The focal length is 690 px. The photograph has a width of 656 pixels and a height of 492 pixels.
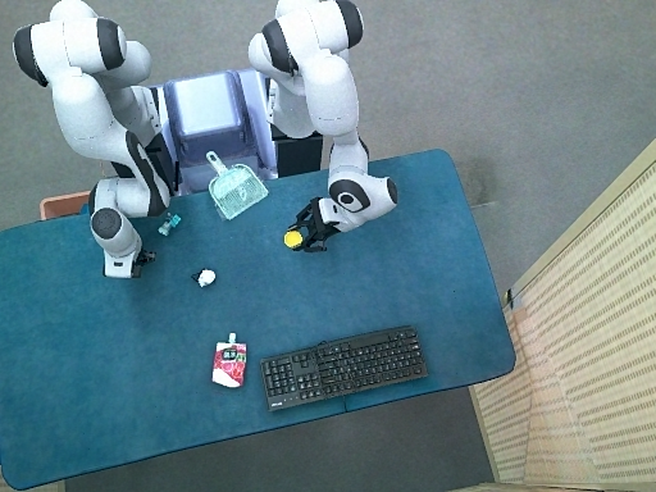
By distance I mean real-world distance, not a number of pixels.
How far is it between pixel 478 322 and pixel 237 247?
0.715 metres

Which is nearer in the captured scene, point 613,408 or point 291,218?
point 613,408

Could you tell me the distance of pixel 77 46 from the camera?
4.484 ft

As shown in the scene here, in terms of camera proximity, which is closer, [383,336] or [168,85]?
[383,336]

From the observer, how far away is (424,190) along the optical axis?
2064mm

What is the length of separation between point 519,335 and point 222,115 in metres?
1.087

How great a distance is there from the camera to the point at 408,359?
1.888 meters

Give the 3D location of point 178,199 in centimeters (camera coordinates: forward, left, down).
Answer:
(201.6, 43.5, -13.6)

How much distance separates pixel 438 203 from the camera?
2.054 meters

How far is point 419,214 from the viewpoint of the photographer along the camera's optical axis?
2.039 meters

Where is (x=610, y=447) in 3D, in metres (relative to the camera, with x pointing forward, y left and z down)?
(1.565, -0.640, 0.457)

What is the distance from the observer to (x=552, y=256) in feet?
5.477

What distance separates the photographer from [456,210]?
2.049 metres

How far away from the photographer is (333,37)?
1.421m

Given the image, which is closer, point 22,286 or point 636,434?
point 636,434

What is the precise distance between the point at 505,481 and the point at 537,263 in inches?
39.15

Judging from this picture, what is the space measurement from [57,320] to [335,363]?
76.8cm
